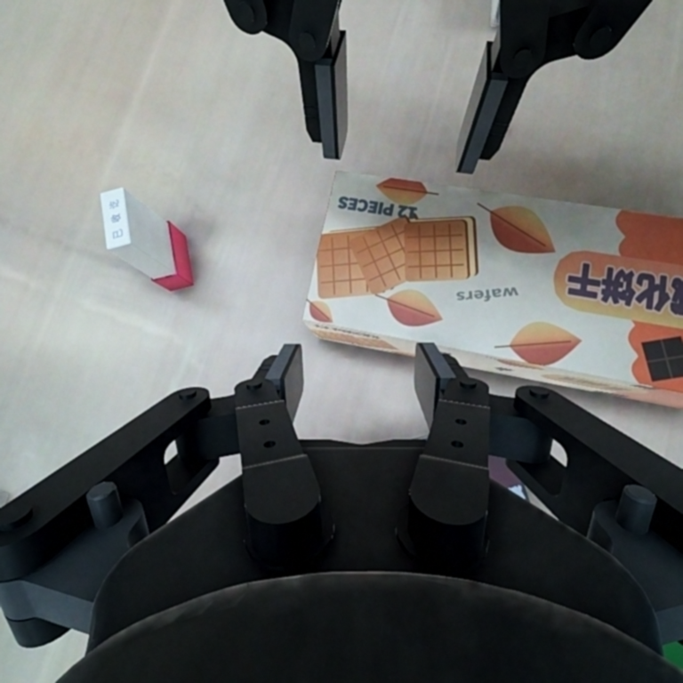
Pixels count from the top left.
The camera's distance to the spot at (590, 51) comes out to 105 mm.
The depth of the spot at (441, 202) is 194 mm.
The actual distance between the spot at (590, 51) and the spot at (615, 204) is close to 174 mm.
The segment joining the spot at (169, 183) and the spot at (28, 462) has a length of 213 mm.
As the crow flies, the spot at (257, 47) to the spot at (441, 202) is 212 mm.
